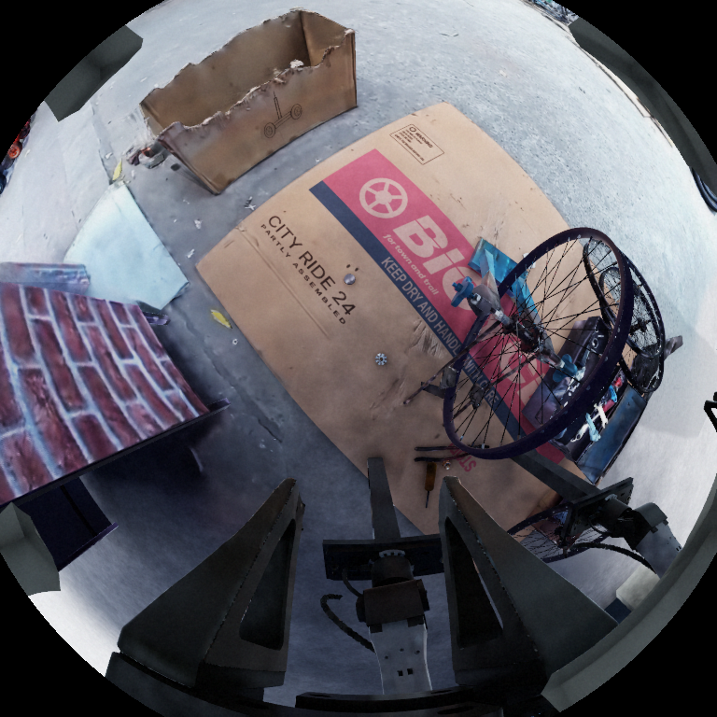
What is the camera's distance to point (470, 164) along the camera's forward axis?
758mm

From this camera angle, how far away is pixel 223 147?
607mm

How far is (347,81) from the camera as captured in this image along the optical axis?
2.007ft

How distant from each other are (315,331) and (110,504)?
4.109ft

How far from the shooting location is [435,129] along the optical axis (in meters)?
0.745

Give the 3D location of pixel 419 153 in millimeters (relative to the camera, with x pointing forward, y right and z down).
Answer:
(752, 205, -687)

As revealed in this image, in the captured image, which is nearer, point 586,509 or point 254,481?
point 586,509

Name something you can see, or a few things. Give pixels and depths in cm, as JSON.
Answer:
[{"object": "black bicycle wheel", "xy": [633, 346], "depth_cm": 59.3}, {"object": "blue wheel stand", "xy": [501, 276], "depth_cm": 73.9}, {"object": "pale sheet", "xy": [119, 266], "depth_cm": 74.5}, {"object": "empty brown cardboard box", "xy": [265, 61], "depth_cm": 55.8}]

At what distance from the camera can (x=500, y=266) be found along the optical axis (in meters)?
0.738

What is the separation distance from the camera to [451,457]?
786mm

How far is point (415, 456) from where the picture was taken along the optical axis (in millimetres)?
794

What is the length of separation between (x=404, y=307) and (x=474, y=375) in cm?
29.1

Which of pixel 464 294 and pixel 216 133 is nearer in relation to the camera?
pixel 464 294

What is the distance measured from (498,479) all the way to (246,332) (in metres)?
0.926

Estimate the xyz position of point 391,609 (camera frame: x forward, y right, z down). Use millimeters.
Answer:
(228, 38, 285)

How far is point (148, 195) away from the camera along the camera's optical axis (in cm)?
75.7

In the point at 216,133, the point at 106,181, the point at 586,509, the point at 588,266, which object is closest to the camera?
the point at 586,509

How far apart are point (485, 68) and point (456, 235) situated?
110.5 cm
